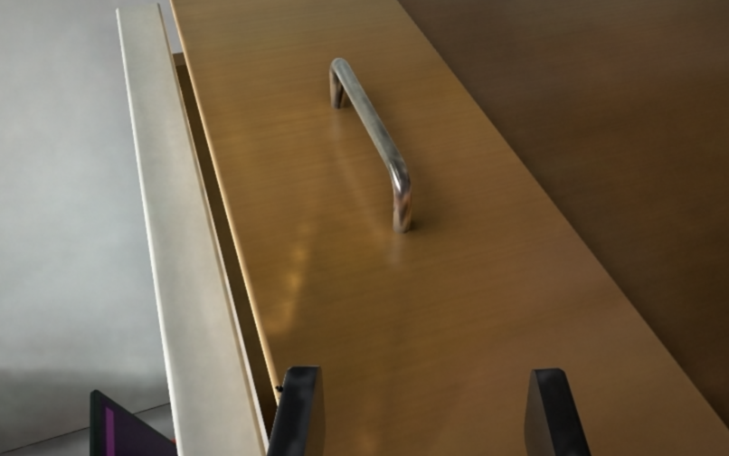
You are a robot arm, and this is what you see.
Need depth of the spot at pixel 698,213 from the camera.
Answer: I'd say 34.5 centimetres.
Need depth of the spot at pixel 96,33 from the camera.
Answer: I'd say 54.3 centimetres.
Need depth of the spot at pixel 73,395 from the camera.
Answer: I'd say 83.7 centimetres.
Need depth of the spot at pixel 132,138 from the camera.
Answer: I'd say 61.7 centimetres.
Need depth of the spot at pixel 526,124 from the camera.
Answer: I'd say 40.4 centimetres.
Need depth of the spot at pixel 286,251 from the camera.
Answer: I'd say 28.4 centimetres.
